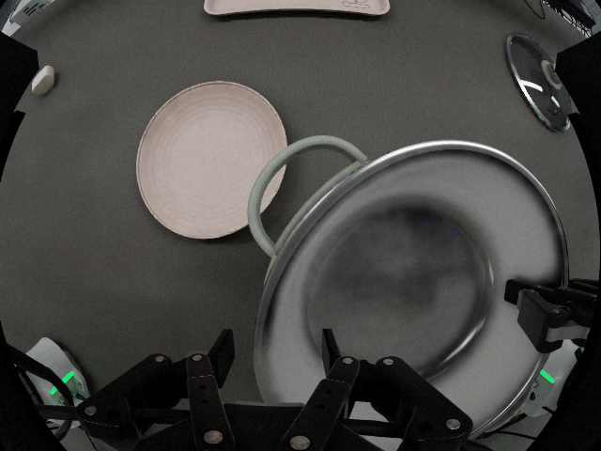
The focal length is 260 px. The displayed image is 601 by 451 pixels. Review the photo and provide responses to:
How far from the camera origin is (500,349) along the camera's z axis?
0.174 m

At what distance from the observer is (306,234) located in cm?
12.1

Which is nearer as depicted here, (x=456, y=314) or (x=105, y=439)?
(x=105, y=439)

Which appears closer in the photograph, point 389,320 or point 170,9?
point 389,320

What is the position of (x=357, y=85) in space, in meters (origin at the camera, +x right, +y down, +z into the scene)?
(0.080, -0.197, 0.315)

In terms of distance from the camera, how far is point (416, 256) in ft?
0.719

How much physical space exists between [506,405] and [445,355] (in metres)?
0.096

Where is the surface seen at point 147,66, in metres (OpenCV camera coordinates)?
(-0.249, -0.259, 0.308)

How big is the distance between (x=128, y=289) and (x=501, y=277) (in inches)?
19.07

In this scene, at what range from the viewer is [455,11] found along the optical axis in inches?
12.20

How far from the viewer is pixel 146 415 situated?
0.202ft

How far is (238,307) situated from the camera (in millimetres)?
324

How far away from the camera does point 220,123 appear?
307 millimetres

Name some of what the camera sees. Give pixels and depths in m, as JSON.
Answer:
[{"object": "clear glass pot lid", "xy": [534, 78], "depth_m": 0.291}, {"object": "pink plate", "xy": [208, 149], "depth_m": 0.309}, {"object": "small white block", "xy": [46, 87], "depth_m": 0.290}]

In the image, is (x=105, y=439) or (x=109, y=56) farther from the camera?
(x=109, y=56)

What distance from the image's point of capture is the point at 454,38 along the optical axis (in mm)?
313

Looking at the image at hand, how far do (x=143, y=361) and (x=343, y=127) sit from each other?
32.4cm

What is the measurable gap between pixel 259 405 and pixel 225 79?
0.372m
